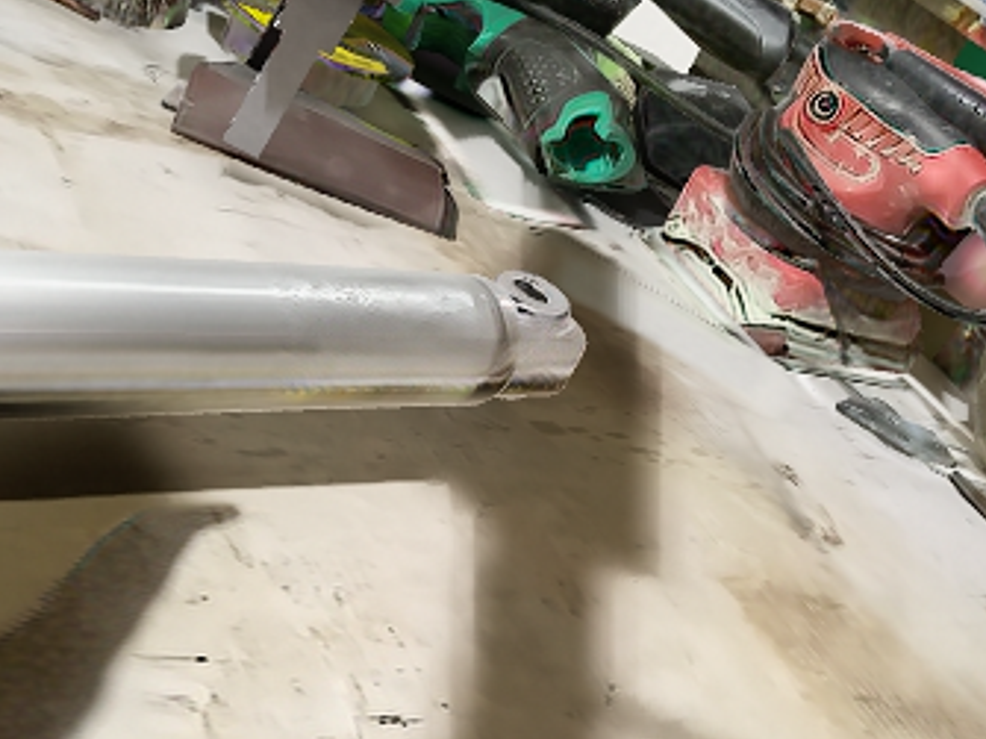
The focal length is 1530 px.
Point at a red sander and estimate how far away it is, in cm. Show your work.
Position in the image: (816, 207)
Edges: (756, 343), (961, 138)
Span in pixels = √((961 − 756)² + (343 − 138)²) = 290 px
True span ≈ 12.2 cm
Distance = focal length × true span / span in pixels = 1530 × 12.2 / 290 = 64.4 cm
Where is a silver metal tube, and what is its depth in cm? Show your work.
Position in the image: (119, 337)
Edges: (139, 256), (139, 414)
Span in pixels = 414 − 256 = 158 px
True span ≈ 3.6 cm
Distance = focal length × true span / span in pixels = 1530 × 3.6 / 158 = 34.9 cm
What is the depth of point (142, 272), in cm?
34.5
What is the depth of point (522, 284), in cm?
44.7
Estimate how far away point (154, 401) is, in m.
0.347
